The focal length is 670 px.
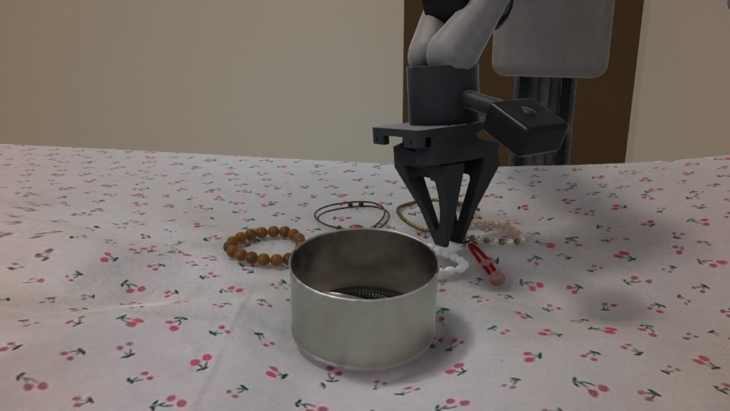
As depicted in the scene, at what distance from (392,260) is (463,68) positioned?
0.154m

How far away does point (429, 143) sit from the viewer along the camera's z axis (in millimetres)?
499

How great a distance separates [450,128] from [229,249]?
21.0 cm

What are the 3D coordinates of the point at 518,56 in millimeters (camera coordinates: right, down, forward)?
(229, -222, 1002)

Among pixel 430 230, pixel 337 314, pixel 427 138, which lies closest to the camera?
pixel 337 314

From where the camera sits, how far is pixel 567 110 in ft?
3.673

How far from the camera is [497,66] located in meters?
1.018

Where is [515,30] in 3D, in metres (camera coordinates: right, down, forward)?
(0.222, -0.258, 0.992)

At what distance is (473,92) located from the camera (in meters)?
0.505

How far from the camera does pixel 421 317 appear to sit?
16.67 inches

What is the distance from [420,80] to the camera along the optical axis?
1.686ft

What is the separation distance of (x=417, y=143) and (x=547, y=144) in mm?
93

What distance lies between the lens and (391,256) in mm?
493

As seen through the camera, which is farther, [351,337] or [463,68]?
[463,68]

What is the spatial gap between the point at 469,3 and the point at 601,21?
0.539 meters

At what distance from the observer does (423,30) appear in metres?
0.532

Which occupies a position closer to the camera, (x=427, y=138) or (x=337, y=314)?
(x=337, y=314)

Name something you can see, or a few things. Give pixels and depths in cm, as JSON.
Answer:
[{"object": "white oval bead bracelet", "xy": [464, 265], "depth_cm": 54.1}, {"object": "amber bead bracelet", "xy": [264, 259], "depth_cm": 55.1}, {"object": "red cord bracelet", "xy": [499, 278], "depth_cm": 51.5}, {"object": "metal tin", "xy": [362, 329], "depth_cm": 40.8}, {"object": "brown cord jewelry", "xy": [361, 205], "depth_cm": 68.5}]
